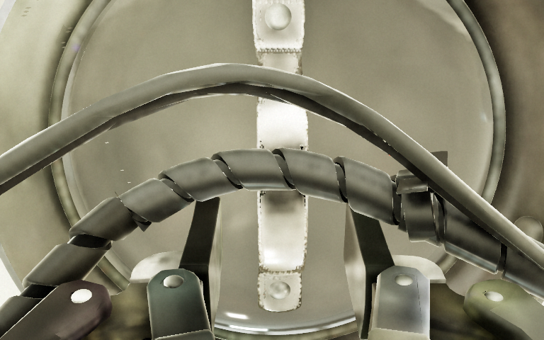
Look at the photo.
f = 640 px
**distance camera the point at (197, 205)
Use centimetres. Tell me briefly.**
Looks like 17.6 cm.

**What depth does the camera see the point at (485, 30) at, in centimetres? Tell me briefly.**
Somewhere near 22.6 cm.

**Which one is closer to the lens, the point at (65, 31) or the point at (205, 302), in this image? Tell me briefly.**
Going with the point at (205, 302).

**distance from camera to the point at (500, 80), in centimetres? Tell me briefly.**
22.7 cm.

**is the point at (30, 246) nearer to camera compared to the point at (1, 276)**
Yes

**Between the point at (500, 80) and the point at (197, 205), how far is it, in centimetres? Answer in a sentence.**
I'd say 12.0 cm.

